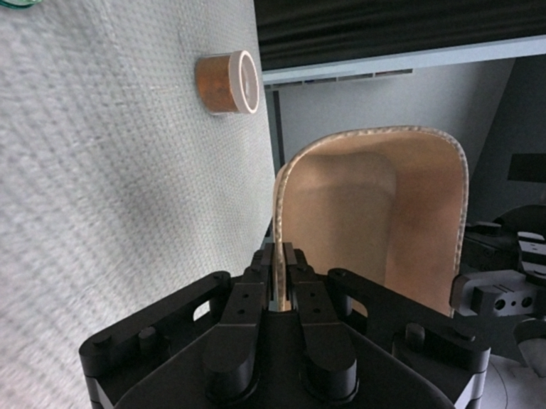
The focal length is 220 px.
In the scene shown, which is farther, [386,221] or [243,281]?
[386,221]

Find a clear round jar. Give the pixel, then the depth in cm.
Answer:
[210, 84], 30.6 cm

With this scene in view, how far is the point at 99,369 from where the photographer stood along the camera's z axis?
0.067 metres

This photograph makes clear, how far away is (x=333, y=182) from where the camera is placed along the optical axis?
0.575 ft

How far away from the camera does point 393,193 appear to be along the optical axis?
0.183 m

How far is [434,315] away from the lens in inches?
3.05

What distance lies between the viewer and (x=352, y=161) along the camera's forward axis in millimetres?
174

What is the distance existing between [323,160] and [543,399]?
2.275 feet

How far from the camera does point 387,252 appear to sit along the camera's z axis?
0.193 m

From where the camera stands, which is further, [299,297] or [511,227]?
[511,227]

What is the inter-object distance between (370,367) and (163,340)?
6.9cm

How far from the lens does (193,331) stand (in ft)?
0.304

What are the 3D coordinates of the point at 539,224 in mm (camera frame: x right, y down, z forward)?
(209, 15, 175)

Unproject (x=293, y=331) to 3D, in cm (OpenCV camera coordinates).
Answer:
(0.7, 4.2, 7.4)

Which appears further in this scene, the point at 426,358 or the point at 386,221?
the point at 386,221

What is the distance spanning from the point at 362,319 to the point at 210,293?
0.233 feet

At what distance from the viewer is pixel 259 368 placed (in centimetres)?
6.1
